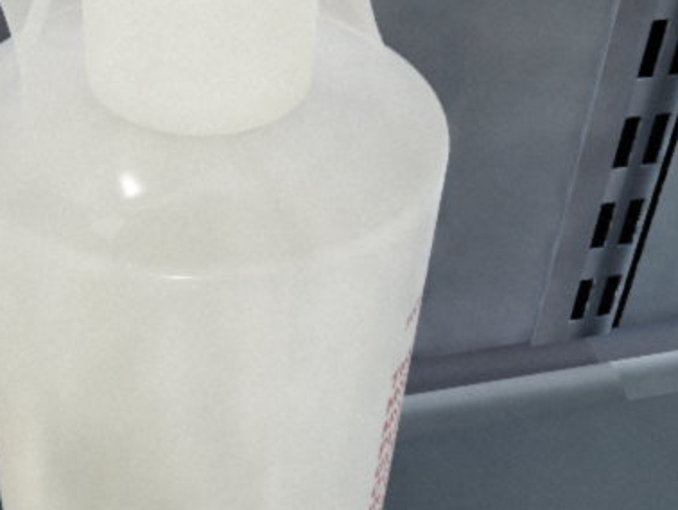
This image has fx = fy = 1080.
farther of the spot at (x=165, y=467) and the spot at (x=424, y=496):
the spot at (x=424, y=496)
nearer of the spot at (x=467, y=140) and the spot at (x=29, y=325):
the spot at (x=29, y=325)
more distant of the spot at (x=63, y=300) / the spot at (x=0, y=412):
the spot at (x=0, y=412)
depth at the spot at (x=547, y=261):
27.7 centimeters
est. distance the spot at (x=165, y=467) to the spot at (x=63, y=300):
2.5 centimeters
